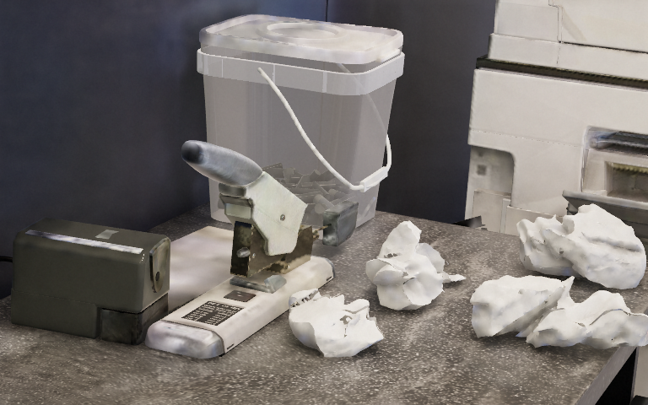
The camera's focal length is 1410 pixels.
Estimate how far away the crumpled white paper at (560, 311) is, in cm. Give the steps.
Actual size ≈ 17.9 cm
Endpoints: (472, 309), (644, 314)
Size in the image = sqrt((644 - 472)^2 + (314 - 309)^2) = 172 px
Distance from the camera = focal length * actual size / size in the image = 1410 * 17.9 / 172 = 146.7 cm
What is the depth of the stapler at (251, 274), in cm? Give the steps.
Actual size ≈ 18.7 cm
Endpoints: (238, 344), (270, 176)
Size in the image = sqrt((270 - 238)^2 + (344 - 176)^2) = 171 px
Distance from the camera = focal length * actual size / size in the image = 1410 * 18.7 / 171 = 154.2 cm
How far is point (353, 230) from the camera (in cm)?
175.9
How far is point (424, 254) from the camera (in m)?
1.662
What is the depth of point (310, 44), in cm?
175.7
